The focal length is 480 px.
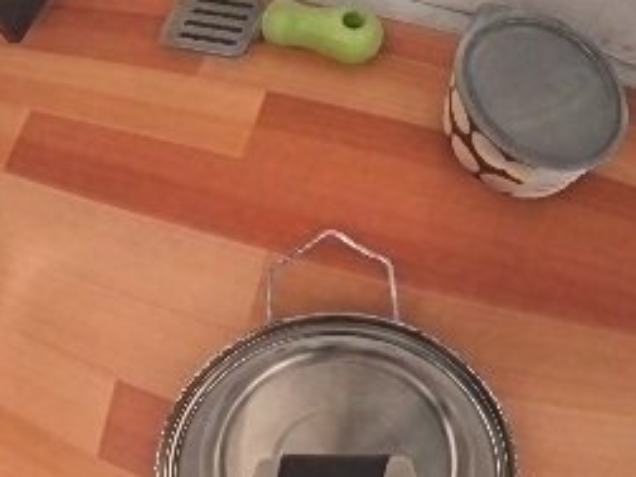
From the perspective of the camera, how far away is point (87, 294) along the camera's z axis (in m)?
0.161

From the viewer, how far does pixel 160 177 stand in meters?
0.171

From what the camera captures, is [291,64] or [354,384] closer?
[354,384]

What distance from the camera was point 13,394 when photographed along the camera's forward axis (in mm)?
152

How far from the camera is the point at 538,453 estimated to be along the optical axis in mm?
141

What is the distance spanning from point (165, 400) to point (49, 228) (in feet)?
0.262

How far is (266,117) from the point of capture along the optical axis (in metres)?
0.175

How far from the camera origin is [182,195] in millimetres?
169

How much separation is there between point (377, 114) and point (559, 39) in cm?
7.4

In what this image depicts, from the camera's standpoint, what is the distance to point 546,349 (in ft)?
0.492

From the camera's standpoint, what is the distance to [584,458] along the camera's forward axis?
0.139 meters

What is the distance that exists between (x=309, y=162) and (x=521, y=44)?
87 mm

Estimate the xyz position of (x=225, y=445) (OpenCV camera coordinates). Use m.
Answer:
(-0.030, 0.068, 0.146)

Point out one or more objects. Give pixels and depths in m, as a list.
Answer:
- can [473, 155]: 0.154 m
- spatula [246, 21]: 0.183 m

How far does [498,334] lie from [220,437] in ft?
0.320

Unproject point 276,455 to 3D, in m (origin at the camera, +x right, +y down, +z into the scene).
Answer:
(-0.014, 0.070, 0.145)
